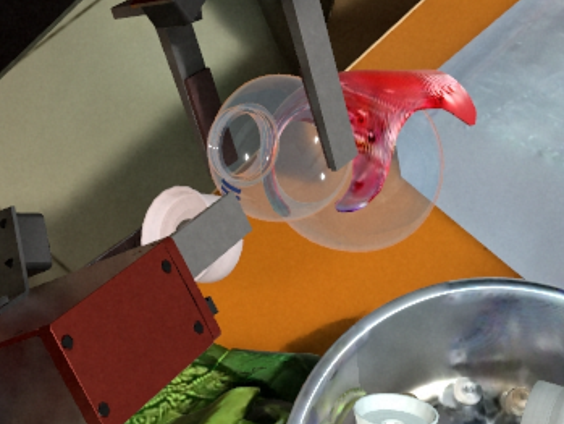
Which is nearer in depth, the clear bottle @ (272,143) or the surface at (189,287)? surface at (189,287)
Can you tell how far the surface at (139,389) is from the camera (mm)? Just the number. 463
Between the red curved sheet @ (393,93) and the surface at (42,345), which is at greater depth? red curved sheet @ (393,93)
